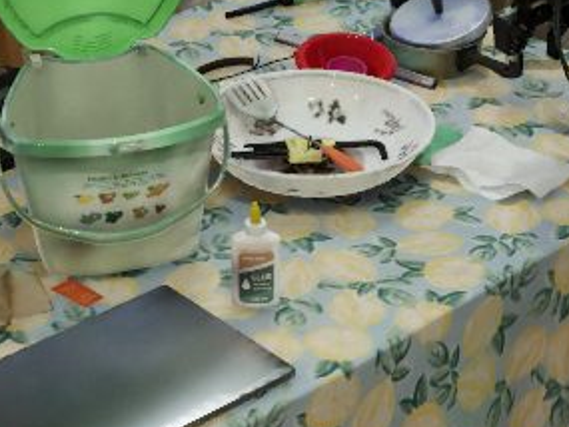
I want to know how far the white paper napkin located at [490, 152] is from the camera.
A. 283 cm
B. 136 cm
A

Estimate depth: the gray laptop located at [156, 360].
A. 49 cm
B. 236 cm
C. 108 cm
B

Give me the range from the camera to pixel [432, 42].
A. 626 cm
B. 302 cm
B

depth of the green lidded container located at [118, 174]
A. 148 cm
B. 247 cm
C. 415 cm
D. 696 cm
B

